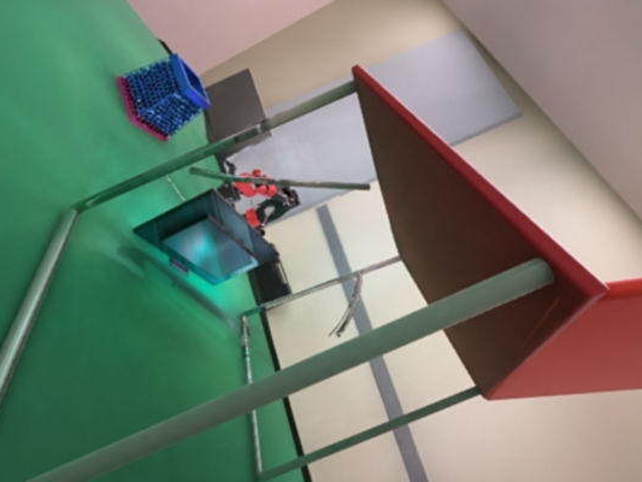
Estimate the camera's range to the flat rectangular panel at (222, 241). Answer in a sentence. Judging by eye, the flat rectangular panel at (222, 241) is 0.63 metres from the camera.
depth of the blue mesh basket at (157, 90)
Answer in a sentence. The distance between the lens and the blue mesh basket at (157, 90) is 0.74 metres.
distance from camera to pixel (29, 384)? Answer in a sentence. The camera sees pixel (29, 384) at a depth of 0.31 metres.
In this image, which is closer: pixel (204, 336) or pixel (600, 360)? Answer in a sentence. Of pixel (204, 336) and pixel (600, 360), the lower depth value goes to pixel (600, 360).
How far away does pixel (407, 428) sit from the point where this was shot? Answer in a sentence. In camera coordinates, pixel (407, 428) has a depth of 1.72 metres.
Say how much deeper pixel (405, 293) sits than pixel (204, 224). Answer in a sentence. Along the optical axis, pixel (405, 293) is offset behind pixel (204, 224) by 1.36 metres.
How far is pixel (243, 303) from where the picture was taken? Answer in a sentence. From the viewpoint of this photo, pixel (243, 303) is 0.89 metres away.
